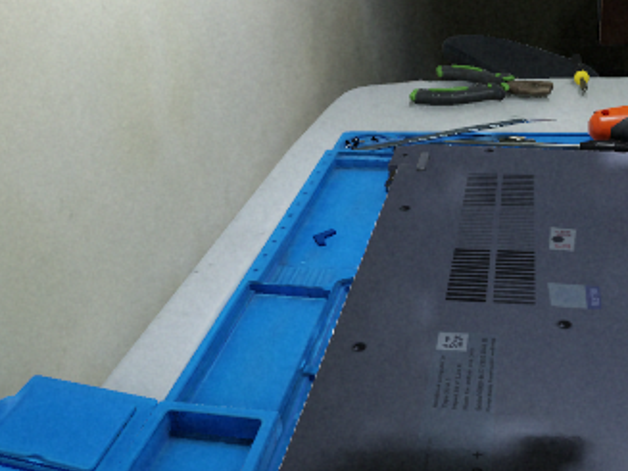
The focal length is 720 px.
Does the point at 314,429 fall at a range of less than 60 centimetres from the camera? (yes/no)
Yes
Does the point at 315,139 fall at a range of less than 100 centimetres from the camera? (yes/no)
Yes
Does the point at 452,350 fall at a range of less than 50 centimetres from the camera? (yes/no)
Yes
